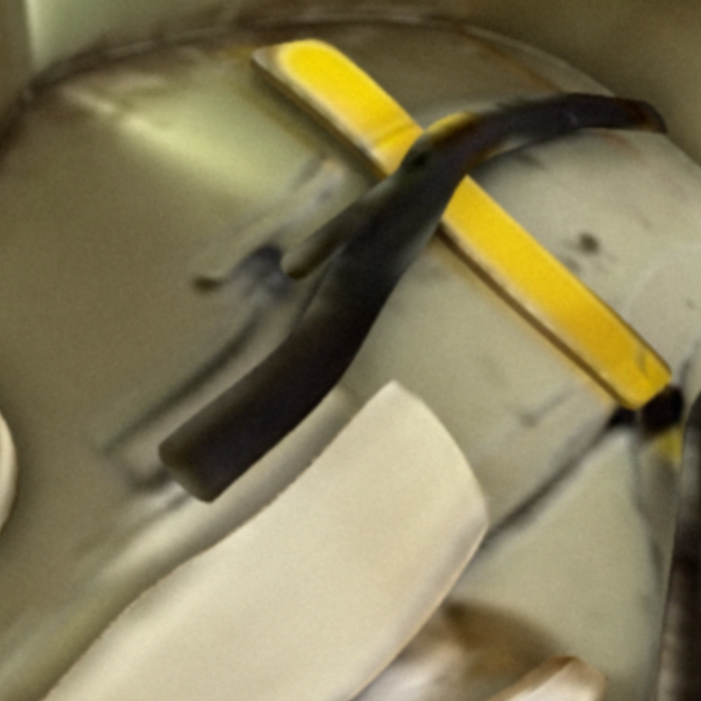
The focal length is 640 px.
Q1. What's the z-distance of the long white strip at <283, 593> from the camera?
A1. 50 millimetres

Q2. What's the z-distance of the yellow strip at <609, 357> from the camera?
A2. 77 millimetres

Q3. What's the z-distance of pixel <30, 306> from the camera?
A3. 62 millimetres

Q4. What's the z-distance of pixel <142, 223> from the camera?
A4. 70 millimetres

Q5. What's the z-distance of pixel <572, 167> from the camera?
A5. 95 millimetres

